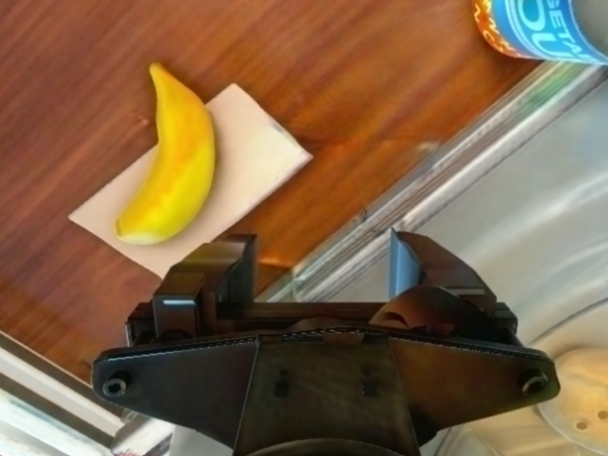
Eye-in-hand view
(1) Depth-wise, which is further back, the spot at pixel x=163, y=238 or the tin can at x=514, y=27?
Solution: The spot at pixel x=163, y=238.
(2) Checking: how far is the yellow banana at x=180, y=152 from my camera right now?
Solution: About 8.5 inches.
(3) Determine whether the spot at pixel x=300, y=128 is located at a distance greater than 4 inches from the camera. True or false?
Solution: True.
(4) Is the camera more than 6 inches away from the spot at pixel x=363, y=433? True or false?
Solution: False.
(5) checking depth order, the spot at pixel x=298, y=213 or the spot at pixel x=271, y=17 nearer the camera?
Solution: The spot at pixel x=271, y=17.
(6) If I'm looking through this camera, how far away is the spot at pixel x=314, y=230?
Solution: About 10.8 inches.
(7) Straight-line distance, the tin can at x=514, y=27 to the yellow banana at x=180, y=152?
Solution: About 6.2 inches.
